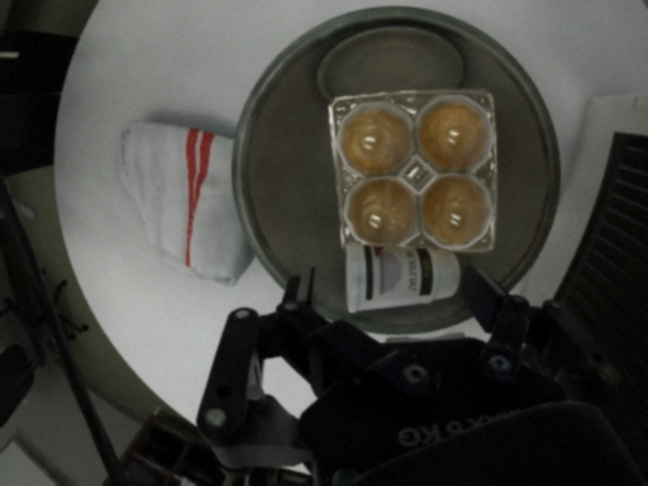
What's the distance to the white container at pixel column 394, row 275 from the camera position?
6.2 inches.
How far do you reckon the white container at pixel column 394, row 275 is from the point at column 523, row 94?
That's roughly 5.2 inches.
depth of the point at column 406, row 47 relative to the point at column 339, row 398, how much more
Estimated 2.5 inches.
Please report how much more distance separates the camera from the point at column 108, row 148 than from the point at column 401, row 14.
Around 5.6 inches, I think.
The point at column 465, row 379 and the point at column 472, row 446: which of them is farther from the lens?
Probably the point at column 465, row 379.
Let me know the depth of the point at column 523, row 94.
Roughly 4.8 inches.
